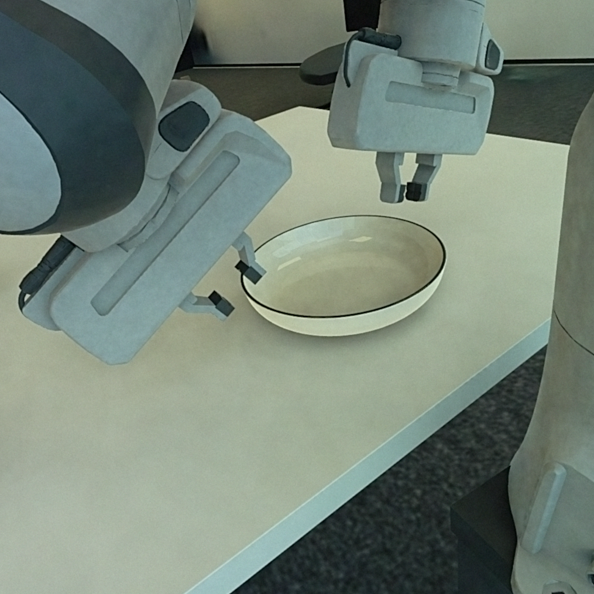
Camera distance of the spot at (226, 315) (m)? About 0.426 m
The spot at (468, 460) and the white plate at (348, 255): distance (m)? About 0.865 m
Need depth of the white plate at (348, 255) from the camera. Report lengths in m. About 0.537 m
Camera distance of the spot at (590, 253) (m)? About 0.207 m
